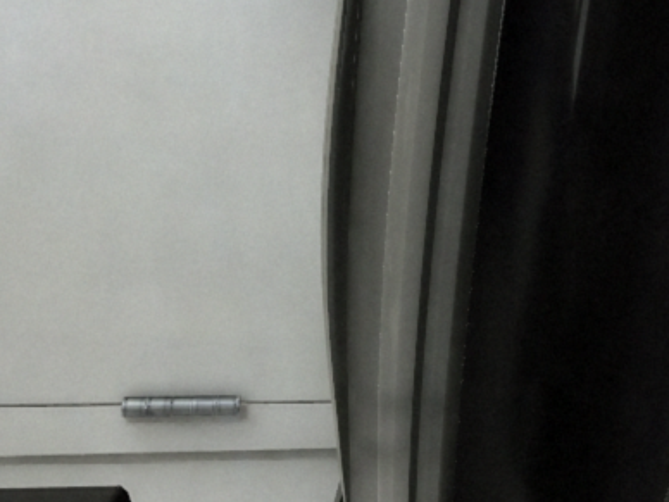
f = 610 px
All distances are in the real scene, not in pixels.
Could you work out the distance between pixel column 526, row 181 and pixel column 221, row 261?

About 61.7 cm, straight-line.

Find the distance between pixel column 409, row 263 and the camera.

About 16.3 cm.

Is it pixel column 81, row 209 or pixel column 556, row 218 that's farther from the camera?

Probably pixel column 81, row 209.

